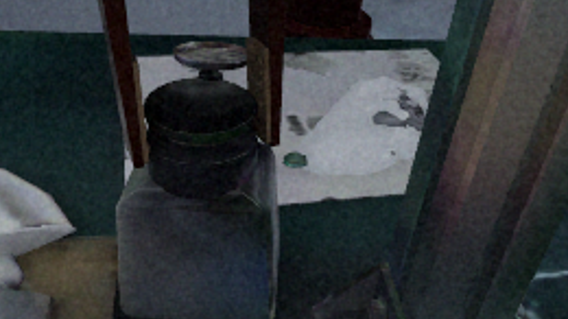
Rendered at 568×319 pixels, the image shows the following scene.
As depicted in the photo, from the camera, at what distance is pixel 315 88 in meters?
0.448

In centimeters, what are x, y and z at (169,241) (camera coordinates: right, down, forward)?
(-4.6, 3.3, 23.1)

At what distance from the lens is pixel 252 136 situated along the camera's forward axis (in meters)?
0.232

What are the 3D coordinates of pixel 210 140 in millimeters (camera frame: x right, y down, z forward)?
(-26, -7, 209)

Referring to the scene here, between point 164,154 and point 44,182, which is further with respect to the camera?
point 44,182

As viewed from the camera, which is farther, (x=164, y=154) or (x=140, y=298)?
(x=140, y=298)

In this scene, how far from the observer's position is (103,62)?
0.459 metres

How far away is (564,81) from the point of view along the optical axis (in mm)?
174

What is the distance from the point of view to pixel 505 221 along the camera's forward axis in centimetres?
20.8

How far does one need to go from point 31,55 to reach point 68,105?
3.41 inches

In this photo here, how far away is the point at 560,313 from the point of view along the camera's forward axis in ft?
0.943

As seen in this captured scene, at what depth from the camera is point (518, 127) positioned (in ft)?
0.570

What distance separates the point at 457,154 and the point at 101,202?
0.211 m

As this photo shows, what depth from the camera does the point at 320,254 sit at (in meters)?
0.307

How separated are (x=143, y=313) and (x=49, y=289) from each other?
1.89 inches

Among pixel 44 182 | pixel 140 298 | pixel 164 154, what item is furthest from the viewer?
pixel 44 182

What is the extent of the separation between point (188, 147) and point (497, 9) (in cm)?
12.0
